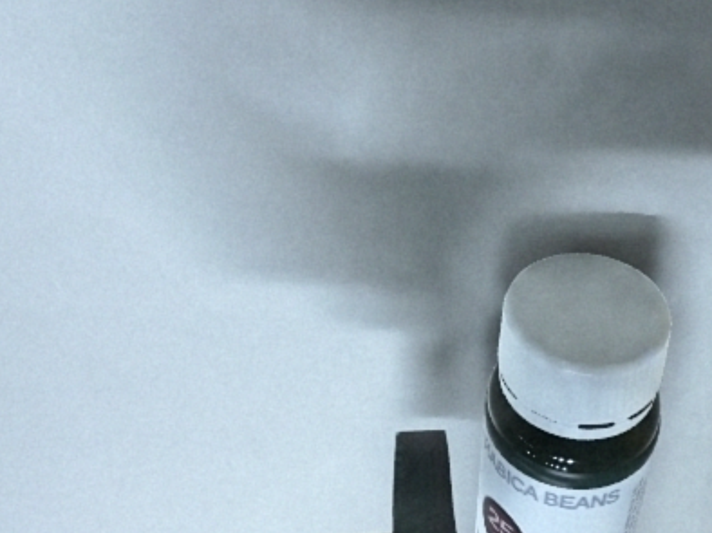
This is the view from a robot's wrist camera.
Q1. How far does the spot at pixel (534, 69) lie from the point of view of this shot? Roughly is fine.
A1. 5 in.

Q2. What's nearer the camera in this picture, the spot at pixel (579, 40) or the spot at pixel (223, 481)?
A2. The spot at pixel (579, 40).

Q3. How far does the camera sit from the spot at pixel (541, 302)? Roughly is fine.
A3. 6 in.

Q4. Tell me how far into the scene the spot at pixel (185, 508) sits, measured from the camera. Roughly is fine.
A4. 8 in.

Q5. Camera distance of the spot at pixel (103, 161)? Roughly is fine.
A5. 6 in.

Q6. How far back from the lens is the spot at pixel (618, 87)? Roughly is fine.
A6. 5 in.

